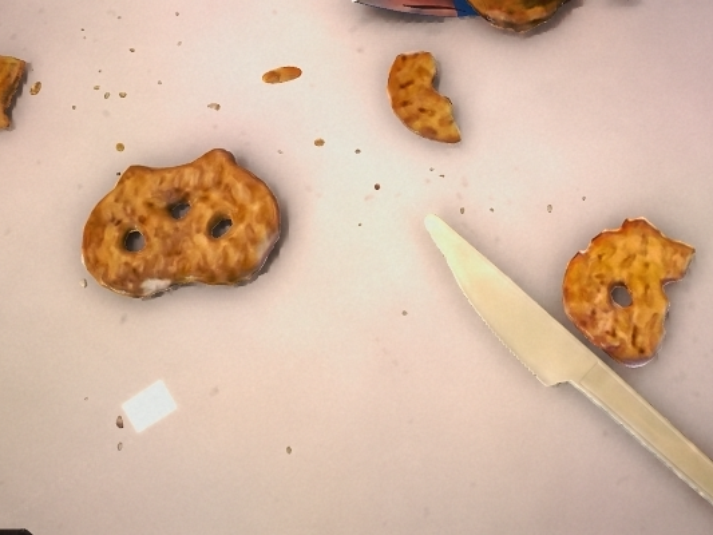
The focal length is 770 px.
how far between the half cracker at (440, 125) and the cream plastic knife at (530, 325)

~6.8 cm.

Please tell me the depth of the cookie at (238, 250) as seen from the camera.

~23.1 cm.

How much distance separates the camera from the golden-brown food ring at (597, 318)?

~22.1 cm.

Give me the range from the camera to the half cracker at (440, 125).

~24.0 cm.

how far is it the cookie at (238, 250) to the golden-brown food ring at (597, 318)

~10.7 cm.

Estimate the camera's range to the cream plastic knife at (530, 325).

~22.5 cm.

